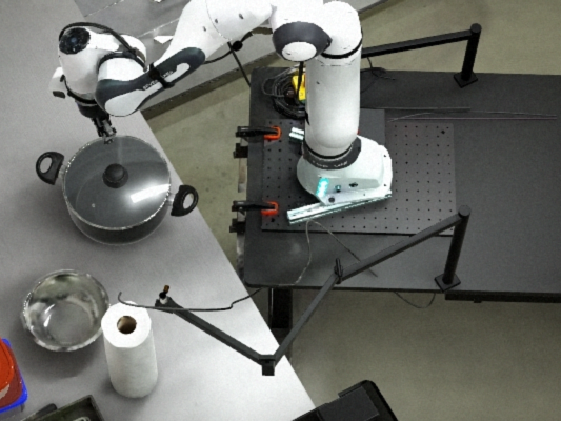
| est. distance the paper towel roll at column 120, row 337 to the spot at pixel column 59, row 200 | 0.58 m |
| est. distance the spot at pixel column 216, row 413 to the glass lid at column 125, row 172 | 0.58 m |
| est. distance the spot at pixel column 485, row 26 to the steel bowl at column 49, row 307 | 2.05 m |
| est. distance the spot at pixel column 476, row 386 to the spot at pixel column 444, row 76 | 1.00 m |
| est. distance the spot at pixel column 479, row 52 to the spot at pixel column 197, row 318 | 2.11 m |
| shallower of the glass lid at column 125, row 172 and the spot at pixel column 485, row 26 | the glass lid at column 125, row 172 |
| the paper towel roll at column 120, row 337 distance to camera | 3.38 m |
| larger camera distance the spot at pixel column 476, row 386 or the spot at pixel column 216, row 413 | the spot at pixel column 476, row 386 |
